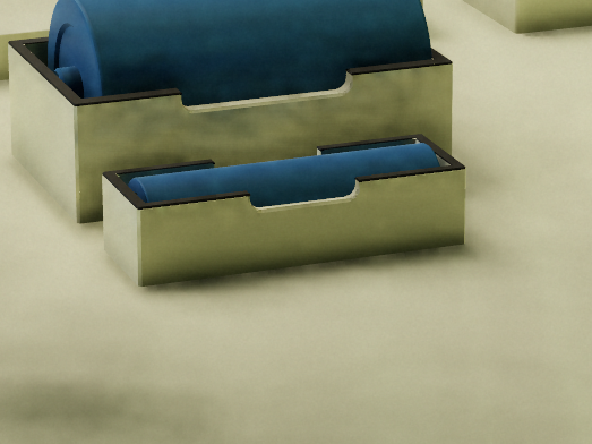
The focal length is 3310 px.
The estimated depth of the spot at 399,31 from the camera is 55.5 cm.
A straight line from the spot at 277,368 to the spot at 496,377 would be 3.2 cm long.
From the viewpoint of this photo, the spot at 267,167 is 52.1 cm away.
The scene depth at the spot at 423,323 is 49.5 cm.
